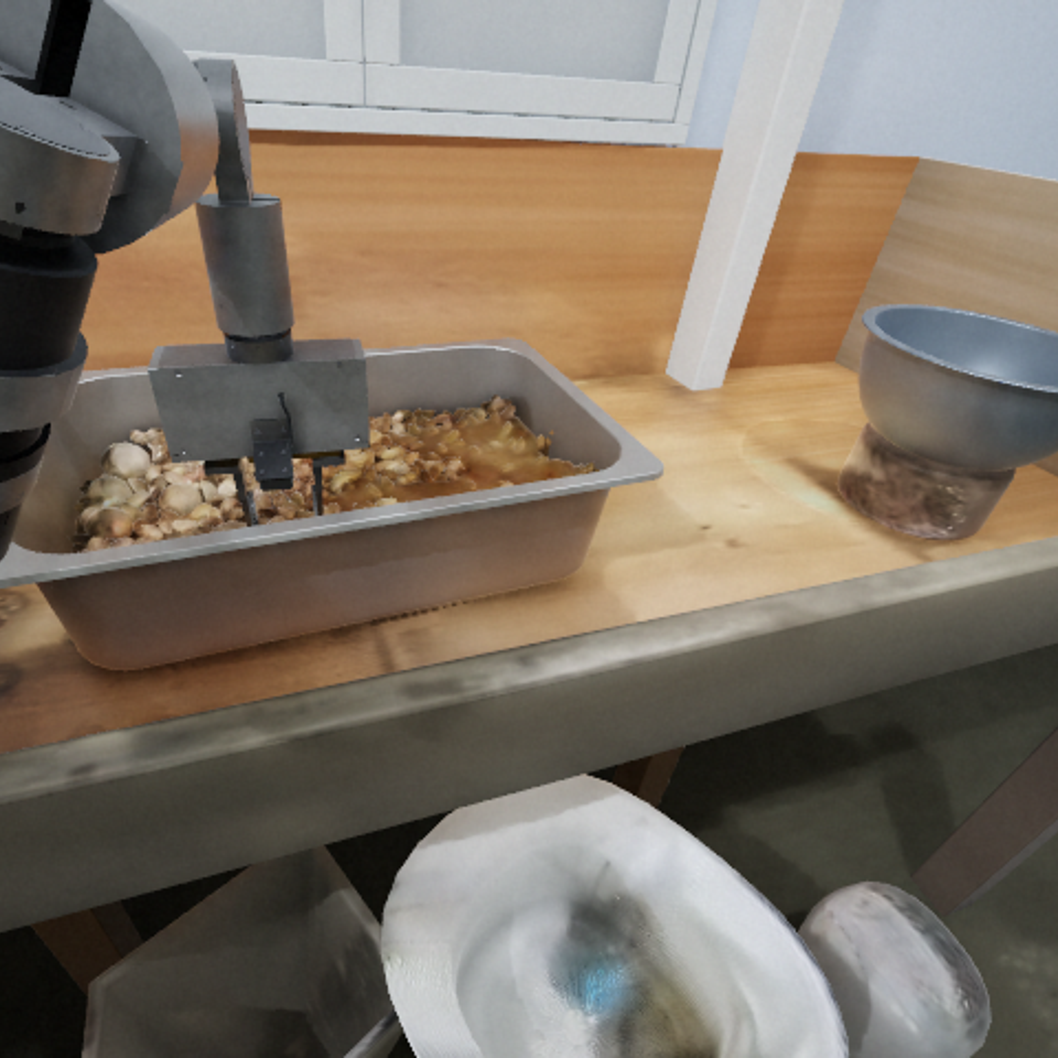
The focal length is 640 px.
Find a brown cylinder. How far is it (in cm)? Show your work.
Location: (955, 510)
Endpoints: (908, 535), (931, 460)
Span in pixels = sqrt((931 - 908)^2 + (535 - 460)^2) = 78 px
Real span: about 8.8 cm
Depth = focal length * real span / span in pixels = 640 * 8.8 / 78 = 72.2 cm
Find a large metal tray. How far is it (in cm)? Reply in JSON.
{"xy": [150, 620], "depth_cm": 48.6}
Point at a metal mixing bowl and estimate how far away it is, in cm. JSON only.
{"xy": [1026, 397], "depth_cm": 60.6}
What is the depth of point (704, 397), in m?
1.028
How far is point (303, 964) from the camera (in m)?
0.916
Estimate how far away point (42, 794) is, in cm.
39.7
